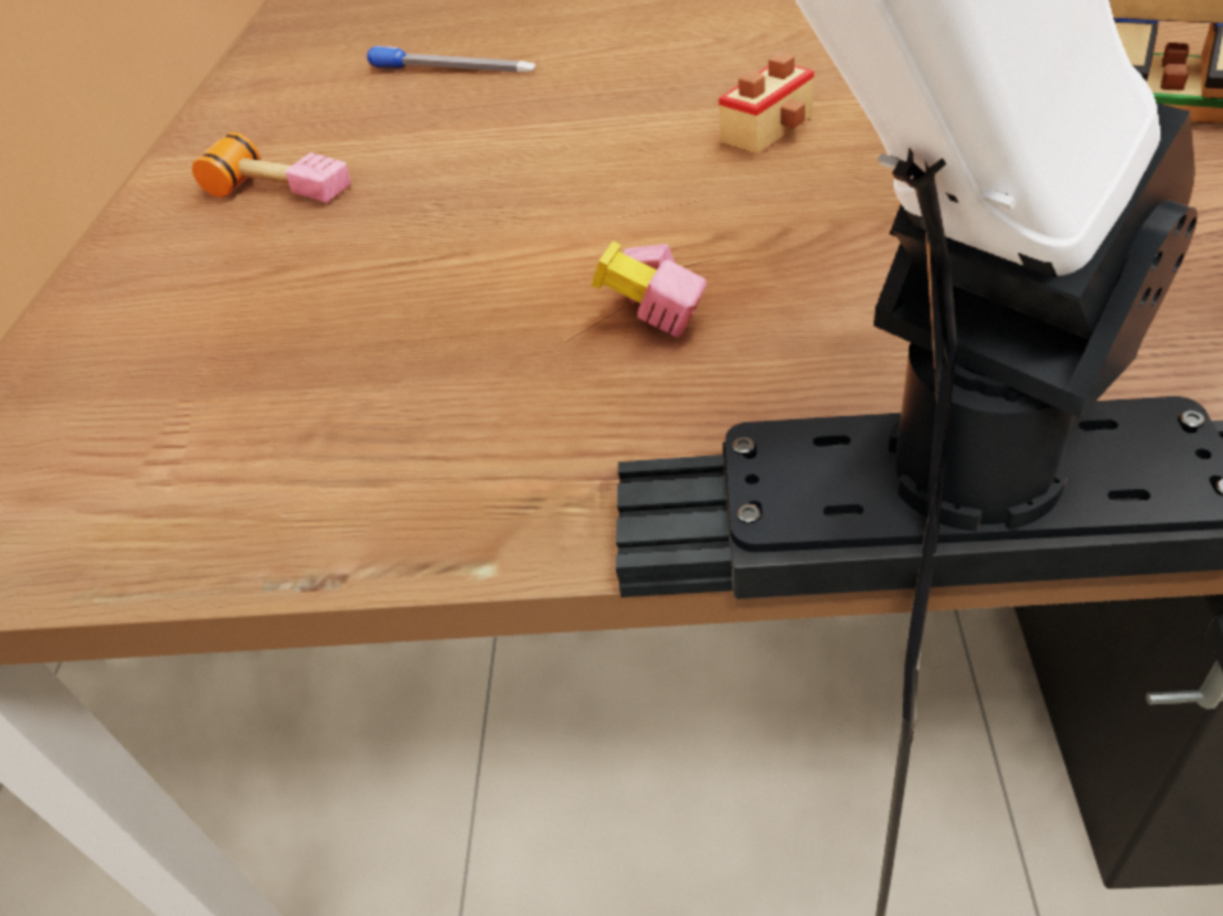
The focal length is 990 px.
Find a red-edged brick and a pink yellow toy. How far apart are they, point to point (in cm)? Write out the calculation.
Red-edged brick: at (772, 96), depth ≈ 63.4 cm
Pink yellow toy: at (644, 281), depth ≈ 51.2 cm
Gap across the image ≈ 16.4 cm
Depth gap = 63.4 - 51.2 = 12.2 cm
Straight-line distance = √(gap across the image² + depth gap²) = √(16.4² + 12.2²) = 20.4 cm
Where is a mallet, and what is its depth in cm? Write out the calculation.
Pixel: (226, 160)
Opposite edges: (192, 163), (347, 170)
Size in the image = √((347 - 192)² + (170 - 163)²) = 155 px
Real size ≈ 10.4 cm
Depth = focal length × real size / size in the image = 990 × 10.4 / 155 = 66.4 cm
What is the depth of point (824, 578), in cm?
39.2
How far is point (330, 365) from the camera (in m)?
0.536
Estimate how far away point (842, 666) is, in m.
1.236
